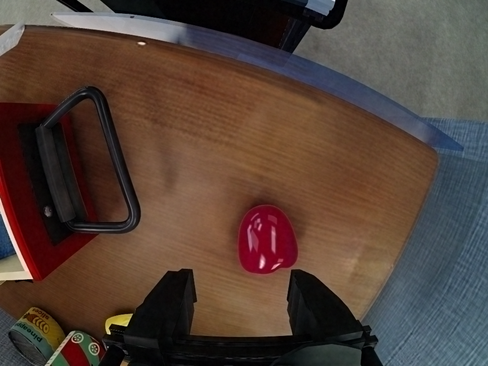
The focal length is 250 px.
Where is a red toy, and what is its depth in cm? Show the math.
Location: (267, 242)
Edges: (259, 205), (272, 273)
Size in pixels = sqrt((272 - 259)^2 + (273 - 205)^2) = 69 px
Real size ≈ 4.6 cm
Depth = focal length * real size / size in pixels = 250 * 4.6 / 69 = 16.7 cm
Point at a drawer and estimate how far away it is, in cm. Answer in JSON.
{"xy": [46, 195], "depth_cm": 13.3}
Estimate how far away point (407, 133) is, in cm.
18.1
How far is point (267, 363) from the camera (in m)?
0.071
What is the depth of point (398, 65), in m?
0.770
